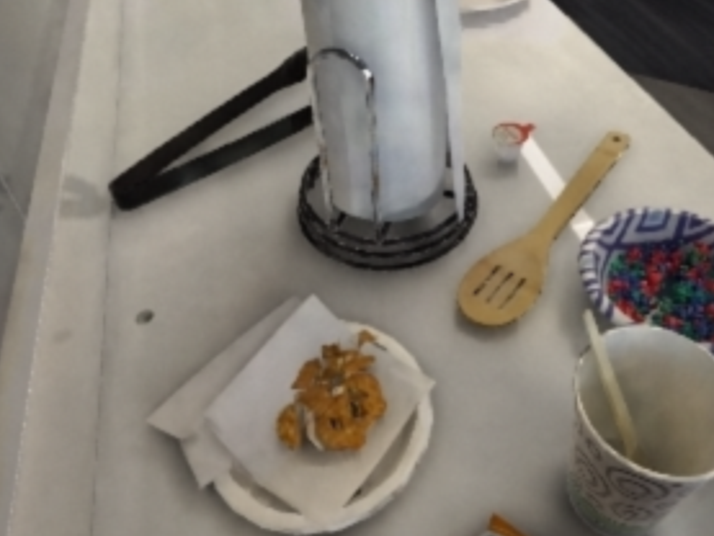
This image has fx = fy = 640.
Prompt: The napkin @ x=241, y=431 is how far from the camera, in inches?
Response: 17.3

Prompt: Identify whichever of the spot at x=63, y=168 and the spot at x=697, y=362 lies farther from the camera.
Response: spot at x=63, y=168

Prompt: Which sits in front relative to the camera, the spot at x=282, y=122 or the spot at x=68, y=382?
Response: spot at x=68, y=382

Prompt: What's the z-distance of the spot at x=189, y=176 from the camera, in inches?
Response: 25.0

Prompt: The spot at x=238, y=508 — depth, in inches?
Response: 16.5

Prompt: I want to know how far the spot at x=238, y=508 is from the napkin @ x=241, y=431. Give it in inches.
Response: 1.8

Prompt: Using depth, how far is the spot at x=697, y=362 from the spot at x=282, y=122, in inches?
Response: 17.9

